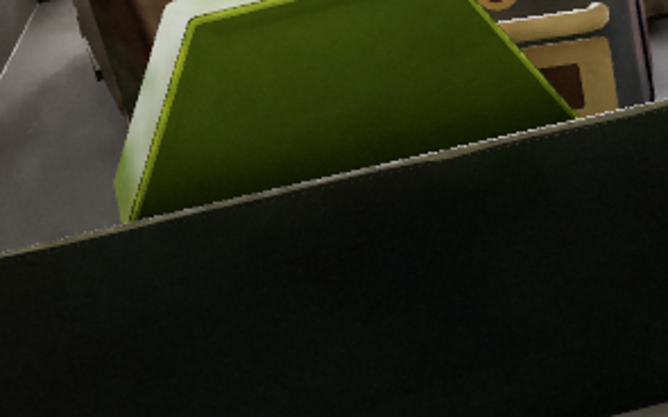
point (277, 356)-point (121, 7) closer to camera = point (277, 356)
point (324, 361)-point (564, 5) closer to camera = point (324, 361)
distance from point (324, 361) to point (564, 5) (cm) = 10.6
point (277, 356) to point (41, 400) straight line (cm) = 2.5
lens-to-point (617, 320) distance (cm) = 17.0
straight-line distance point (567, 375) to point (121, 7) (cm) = 15.9
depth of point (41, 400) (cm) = 16.5
